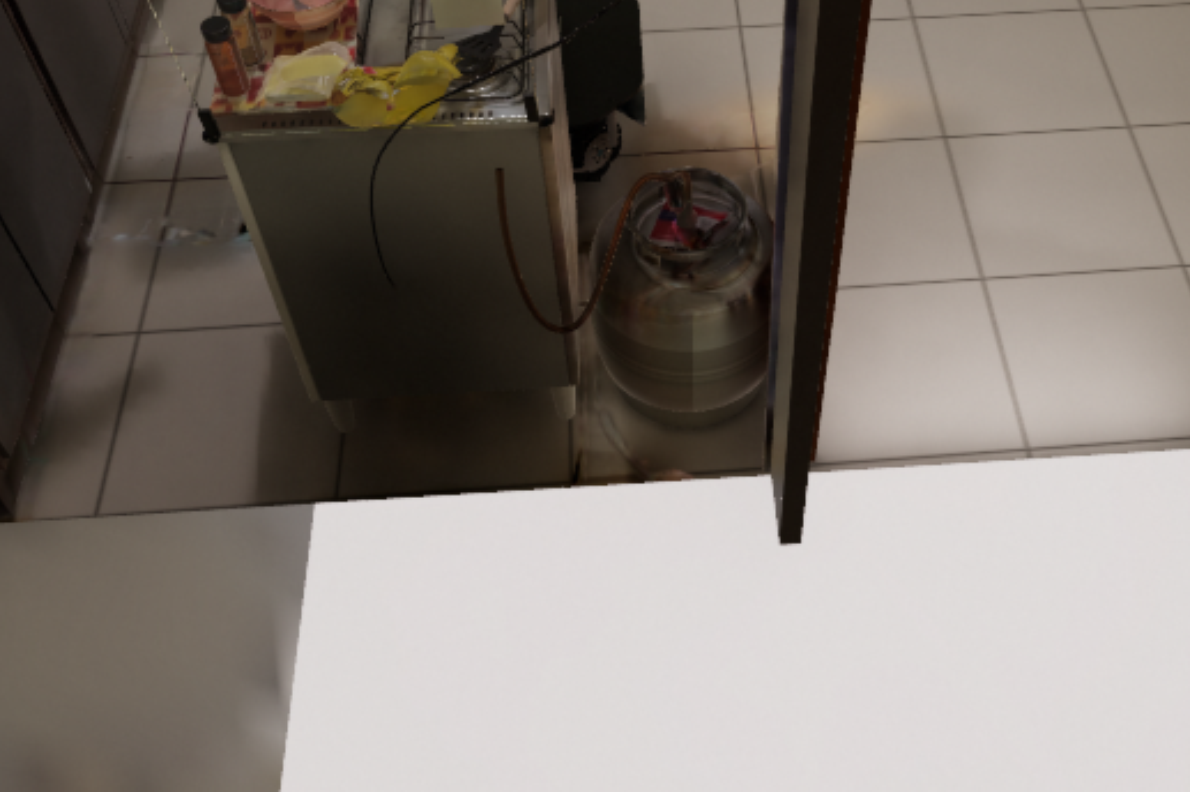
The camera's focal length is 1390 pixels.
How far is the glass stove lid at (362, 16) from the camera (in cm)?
177.8
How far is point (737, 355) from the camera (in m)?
2.459
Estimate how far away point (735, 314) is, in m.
2.383
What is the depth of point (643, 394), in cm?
254.7
